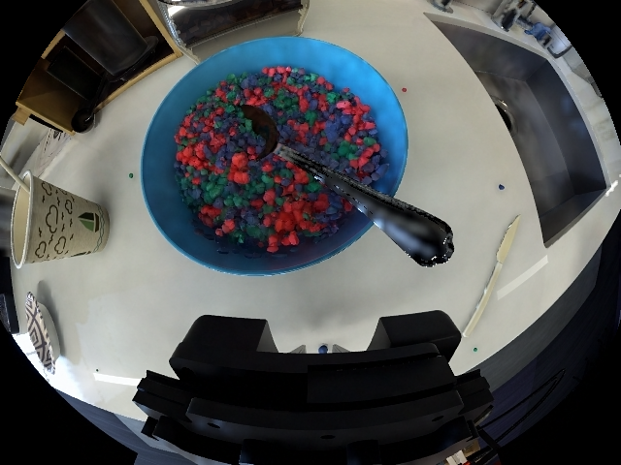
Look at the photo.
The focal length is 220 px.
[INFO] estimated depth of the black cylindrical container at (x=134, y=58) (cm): 15.9
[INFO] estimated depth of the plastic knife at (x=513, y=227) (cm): 16.8
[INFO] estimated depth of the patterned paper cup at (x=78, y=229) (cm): 13.0
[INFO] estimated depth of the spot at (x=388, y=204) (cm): 10.2
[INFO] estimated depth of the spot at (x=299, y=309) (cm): 17.0
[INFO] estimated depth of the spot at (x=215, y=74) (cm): 13.7
